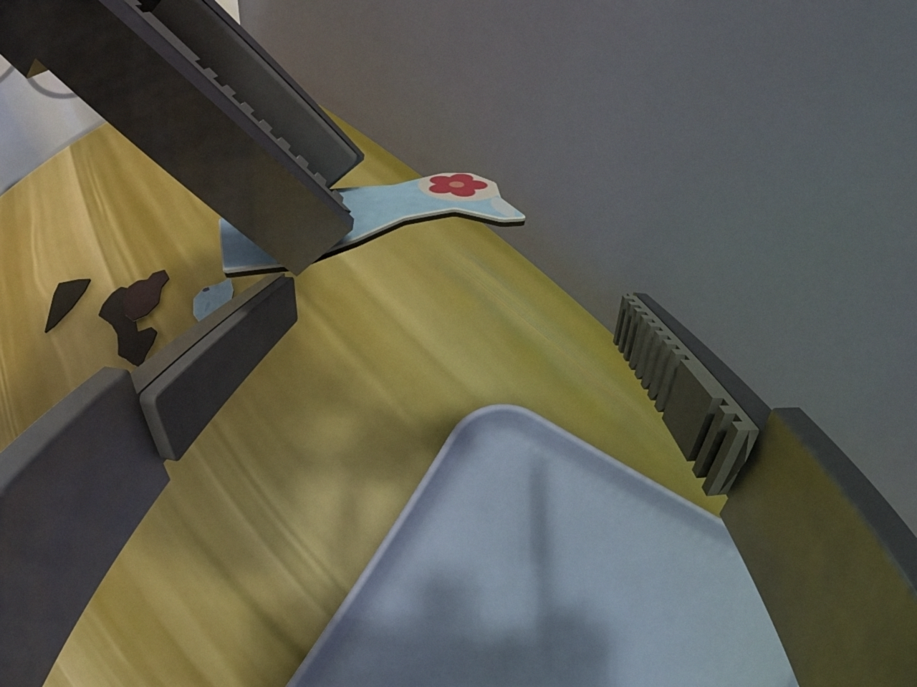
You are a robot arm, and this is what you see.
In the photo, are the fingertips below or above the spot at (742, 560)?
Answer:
above
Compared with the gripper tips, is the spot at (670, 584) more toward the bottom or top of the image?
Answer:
bottom
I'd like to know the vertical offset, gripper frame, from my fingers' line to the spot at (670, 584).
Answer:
down by 6.6 inches
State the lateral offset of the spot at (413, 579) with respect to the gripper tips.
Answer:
left by 0.8 inches
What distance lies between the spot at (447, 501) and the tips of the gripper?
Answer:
about 5.1 inches
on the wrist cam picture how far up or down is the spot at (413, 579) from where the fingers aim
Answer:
down by 5.5 inches
